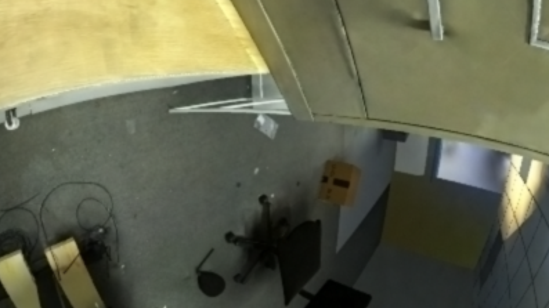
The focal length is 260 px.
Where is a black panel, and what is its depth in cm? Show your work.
Location: (339, 305)
Edges: (283, 296), (320, 222)
Apparent span = √((320 - 283)² + (296 - 222)²) = 83 px
Actual span ≈ 54.9 cm
Distance from the camera = focal length × actual span / apparent span = 260 × 54.9 / 83 = 172.0 cm
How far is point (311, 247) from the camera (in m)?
1.66
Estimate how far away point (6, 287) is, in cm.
57.3
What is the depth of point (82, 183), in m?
0.90
